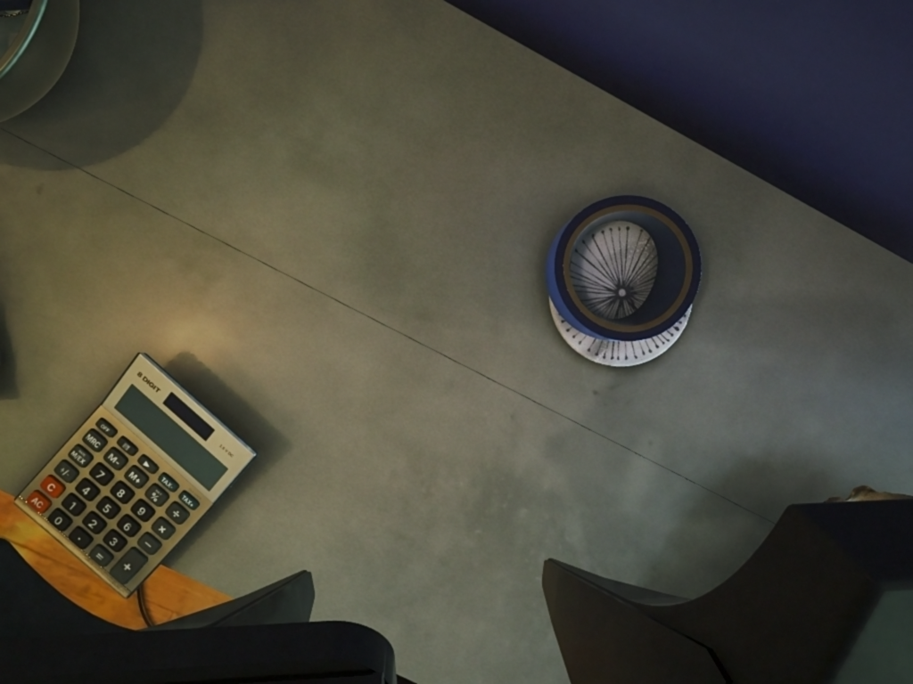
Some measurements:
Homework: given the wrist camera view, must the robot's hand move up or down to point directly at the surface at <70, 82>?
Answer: up
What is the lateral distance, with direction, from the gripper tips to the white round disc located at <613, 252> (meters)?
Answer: right by 0.133 m
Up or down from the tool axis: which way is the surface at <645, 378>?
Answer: down
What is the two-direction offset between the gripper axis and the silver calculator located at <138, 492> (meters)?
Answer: left by 0.194 m, down by 0.086 m
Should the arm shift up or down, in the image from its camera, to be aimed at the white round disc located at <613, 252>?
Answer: up
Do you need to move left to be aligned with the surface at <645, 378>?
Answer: nope
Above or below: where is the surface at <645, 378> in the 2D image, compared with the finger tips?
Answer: above
